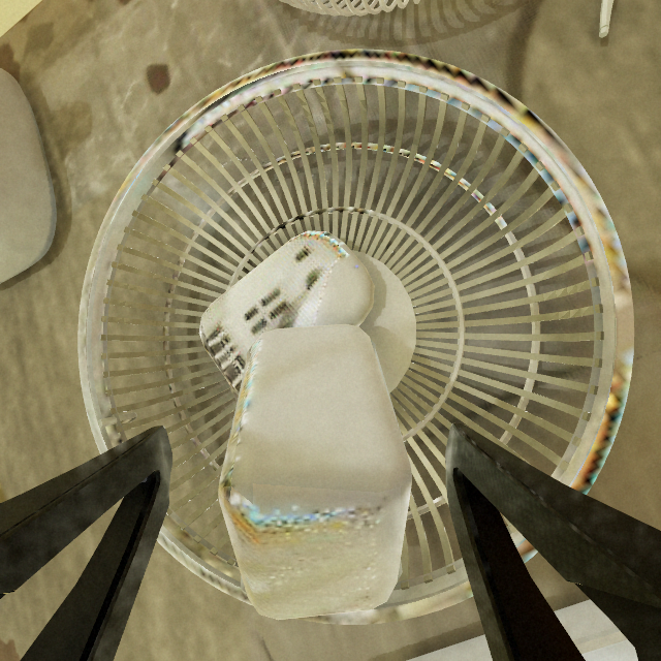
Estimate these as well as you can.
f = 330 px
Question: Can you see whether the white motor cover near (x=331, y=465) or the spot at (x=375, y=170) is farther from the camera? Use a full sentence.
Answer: In this photo, of the white motor cover near (x=331, y=465) and the spot at (x=375, y=170), the more distant one is the spot at (x=375, y=170).

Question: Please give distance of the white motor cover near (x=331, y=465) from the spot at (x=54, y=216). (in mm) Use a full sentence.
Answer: The 3D distance between the white motor cover near (x=331, y=465) and the spot at (x=54, y=216) comes to 264 millimeters.

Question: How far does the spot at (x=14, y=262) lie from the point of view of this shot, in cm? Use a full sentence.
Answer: The distance between the lens and the spot at (x=14, y=262) is 21.8 centimeters.

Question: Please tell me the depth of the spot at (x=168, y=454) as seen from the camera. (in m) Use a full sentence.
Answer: The camera is separated from the spot at (x=168, y=454) by 0.097 meters.

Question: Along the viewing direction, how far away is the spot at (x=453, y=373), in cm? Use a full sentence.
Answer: The spot at (x=453, y=373) has a depth from the camera of 15.6 centimeters.

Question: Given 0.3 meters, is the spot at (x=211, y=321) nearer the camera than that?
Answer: Yes.

